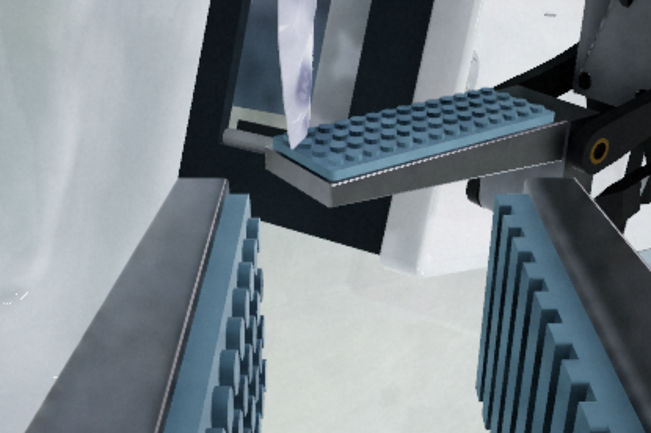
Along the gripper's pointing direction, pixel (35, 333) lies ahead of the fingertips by 10.5 inches.
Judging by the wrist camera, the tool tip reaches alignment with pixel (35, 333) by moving down.
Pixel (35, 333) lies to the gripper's left.
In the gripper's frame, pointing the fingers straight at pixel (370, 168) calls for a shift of 0.1 inches right and 0.8 inches down.
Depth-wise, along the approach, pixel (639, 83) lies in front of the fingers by 5.1 inches.
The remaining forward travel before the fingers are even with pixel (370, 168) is 3.1 inches.
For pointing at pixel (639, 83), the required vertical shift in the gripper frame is down.
